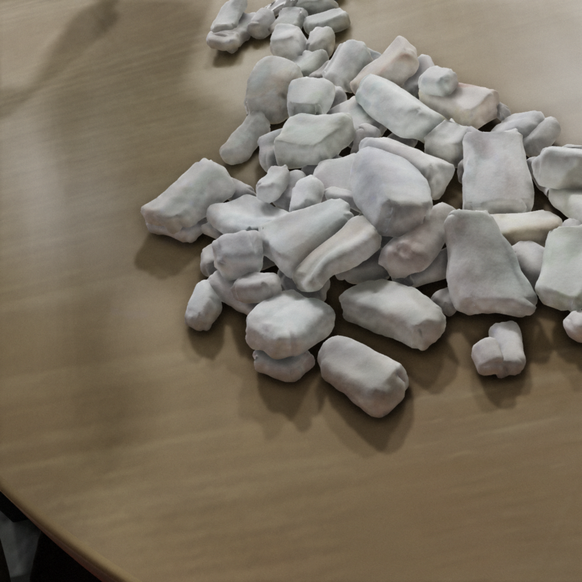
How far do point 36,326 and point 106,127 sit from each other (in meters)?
0.112

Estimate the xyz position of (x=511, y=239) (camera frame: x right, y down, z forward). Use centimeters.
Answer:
(6.5, -1.5, 23.6)

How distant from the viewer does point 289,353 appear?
0.228 m

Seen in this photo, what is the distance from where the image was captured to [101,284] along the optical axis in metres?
0.282

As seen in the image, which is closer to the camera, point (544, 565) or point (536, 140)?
point (544, 565)

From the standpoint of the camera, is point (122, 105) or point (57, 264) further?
point (122, 105)

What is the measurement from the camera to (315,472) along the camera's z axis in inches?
8.32

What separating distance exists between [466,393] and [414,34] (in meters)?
0.184

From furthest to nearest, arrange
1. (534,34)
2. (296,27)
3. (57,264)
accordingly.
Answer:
(296,27)
(534,34)
(57,264)

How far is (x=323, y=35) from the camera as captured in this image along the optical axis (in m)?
0.338

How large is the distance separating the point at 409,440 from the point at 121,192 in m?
0.163

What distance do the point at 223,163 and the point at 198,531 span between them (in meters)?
0.152

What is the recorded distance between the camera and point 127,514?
8.54 inches

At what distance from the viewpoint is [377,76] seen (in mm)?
298

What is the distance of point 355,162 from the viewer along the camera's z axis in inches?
10.12

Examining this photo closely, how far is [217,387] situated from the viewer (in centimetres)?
23.9

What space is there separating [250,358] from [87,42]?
0.785ft

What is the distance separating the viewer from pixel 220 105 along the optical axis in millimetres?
340

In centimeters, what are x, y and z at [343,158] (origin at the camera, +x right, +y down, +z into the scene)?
(1.8, -4.6, 28.0)

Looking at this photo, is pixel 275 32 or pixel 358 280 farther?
pixel 275 32

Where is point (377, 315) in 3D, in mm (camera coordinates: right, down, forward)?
(25, 7, 231)

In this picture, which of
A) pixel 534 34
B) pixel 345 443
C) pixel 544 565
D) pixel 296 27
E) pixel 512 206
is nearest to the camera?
pixel 544 565

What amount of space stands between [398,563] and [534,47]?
0.213 meters
